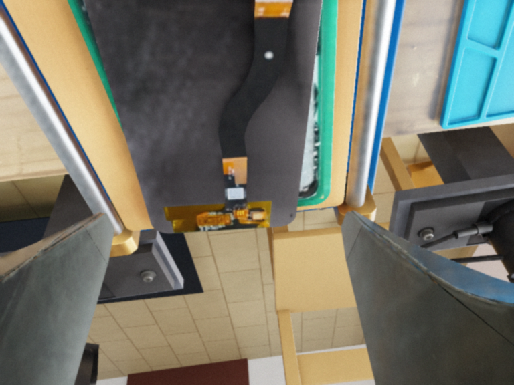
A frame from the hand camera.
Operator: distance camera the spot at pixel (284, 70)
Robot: approx. 14.3 cm
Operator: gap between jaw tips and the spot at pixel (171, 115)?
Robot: approx. 4.2 cm
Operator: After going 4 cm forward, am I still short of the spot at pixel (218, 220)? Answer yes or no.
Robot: no
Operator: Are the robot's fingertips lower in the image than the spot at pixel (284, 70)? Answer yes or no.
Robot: yes
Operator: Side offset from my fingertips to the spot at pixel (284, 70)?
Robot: right by 2.1 cm
